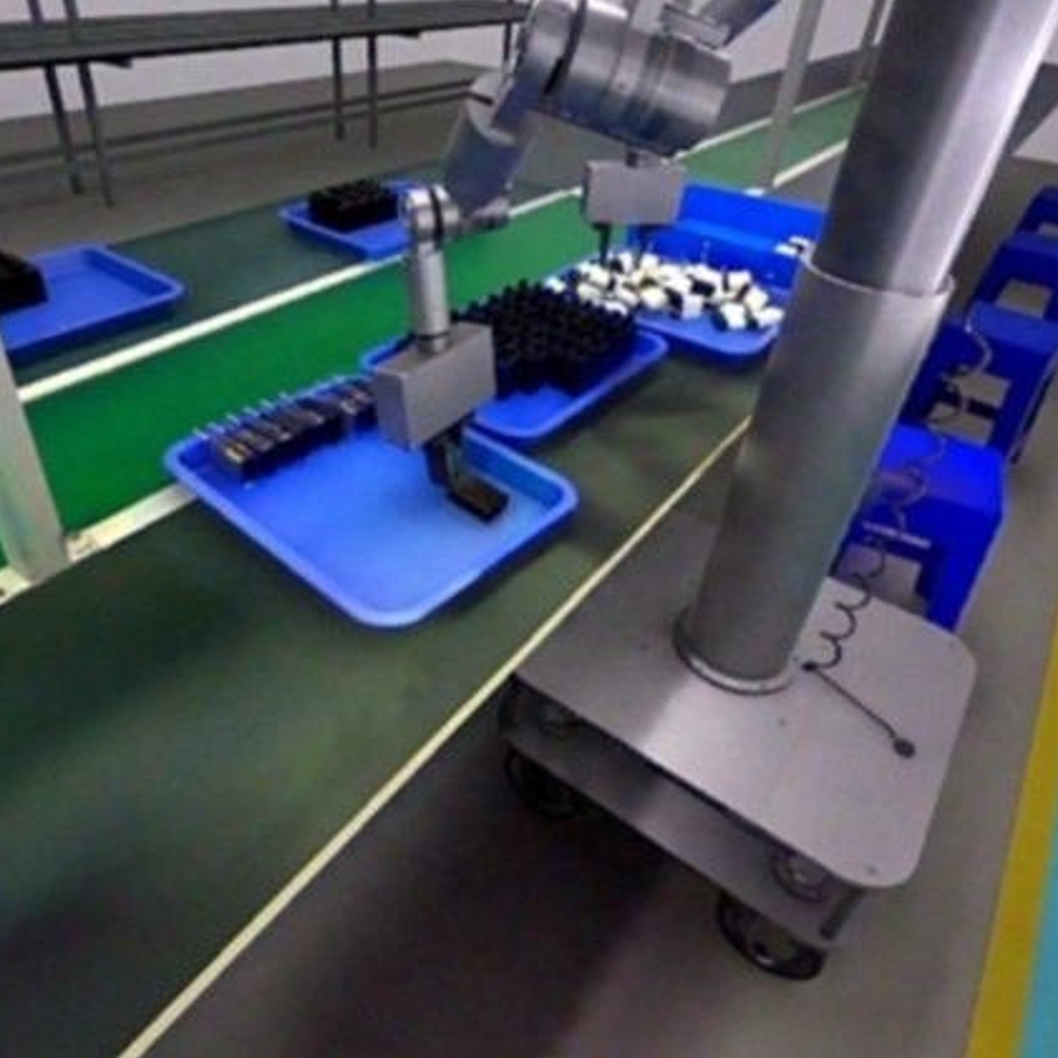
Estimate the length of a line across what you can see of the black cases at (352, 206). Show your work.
Physical size ≈ 19.6 cm
Opposite edges: (310, 216), (398, 196)
Apparent size = √((398 - 310)² + (216 - 196)²) = 90 px
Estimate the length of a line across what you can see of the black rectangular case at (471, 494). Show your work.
Physical size ≈ 6.4 cm
Opposite edges: (453, 483), (500, 511)
Apparent size = √((500 - 453)² + (511 - 483)²) = 55 px
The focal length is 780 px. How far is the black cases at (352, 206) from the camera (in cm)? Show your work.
Distance = focal length × physical size / apparent size = 780 × 19.6 / 90 = 169.9 cm
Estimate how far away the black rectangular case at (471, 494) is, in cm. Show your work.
Distance = focal length × physical size / apparent size = 780 × 6.4 / 55 = 90.8 cm
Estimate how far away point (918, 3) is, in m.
0.69
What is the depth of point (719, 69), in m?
0.52
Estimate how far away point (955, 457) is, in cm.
163.5
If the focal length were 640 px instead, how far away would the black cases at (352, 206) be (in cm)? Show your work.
Distance = focal length × physical size / apparent size = 640 × 19.6 / 90 = 139.4 cm
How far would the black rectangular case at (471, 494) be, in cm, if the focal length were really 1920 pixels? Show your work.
Distance = focal length × physical size / apparent size = 1920 × 6.4 / 55 = 223.4 cm
